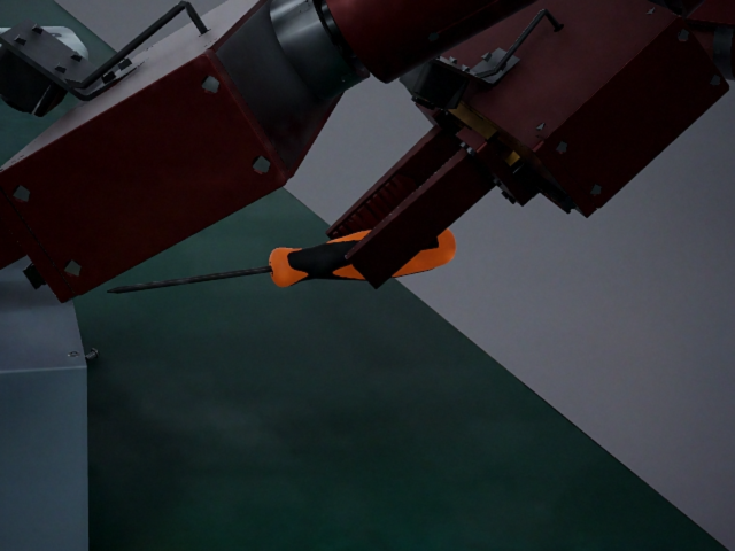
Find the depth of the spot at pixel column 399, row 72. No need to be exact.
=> 46 centimetres.
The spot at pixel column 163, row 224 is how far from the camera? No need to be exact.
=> 42 centimetres.
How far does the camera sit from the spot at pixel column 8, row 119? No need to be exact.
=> 101 centimetres.
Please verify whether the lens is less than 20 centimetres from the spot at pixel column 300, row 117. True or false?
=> False.
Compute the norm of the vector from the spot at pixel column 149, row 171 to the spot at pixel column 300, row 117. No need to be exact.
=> 6 centimetres.
